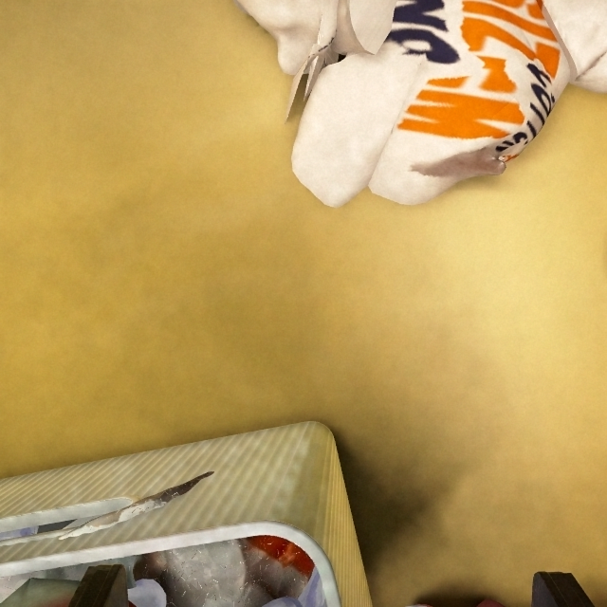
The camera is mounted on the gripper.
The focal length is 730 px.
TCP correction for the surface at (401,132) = Right: 45mm and up: 104mm
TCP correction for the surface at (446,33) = Right: 64mm and up: 150mm
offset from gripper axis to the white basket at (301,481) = Left: 6mm and down: 50mm
